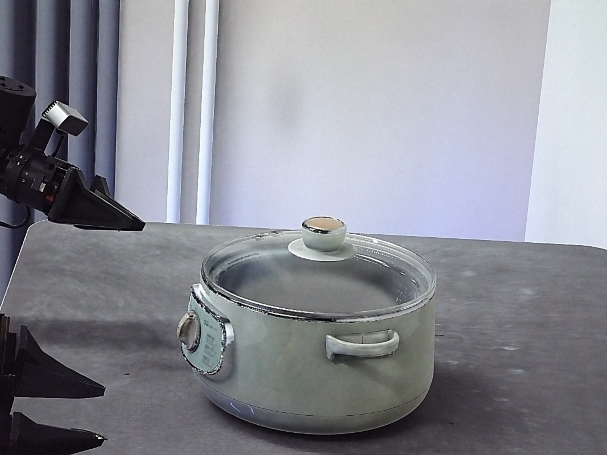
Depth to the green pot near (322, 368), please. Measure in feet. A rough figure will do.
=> 6 feet.
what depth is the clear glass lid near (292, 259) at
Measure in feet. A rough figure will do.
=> 6 feet.
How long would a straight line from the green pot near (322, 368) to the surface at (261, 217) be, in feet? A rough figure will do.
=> 4 feet.
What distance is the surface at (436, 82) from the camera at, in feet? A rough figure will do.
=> 10 feet.
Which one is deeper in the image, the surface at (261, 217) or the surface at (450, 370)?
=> The surface at (261, 217).
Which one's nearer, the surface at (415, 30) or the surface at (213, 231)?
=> The surface at (213, 231).
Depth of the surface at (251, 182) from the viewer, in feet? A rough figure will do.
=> 10 feet.
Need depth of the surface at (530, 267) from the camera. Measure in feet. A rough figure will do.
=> 7 feet.
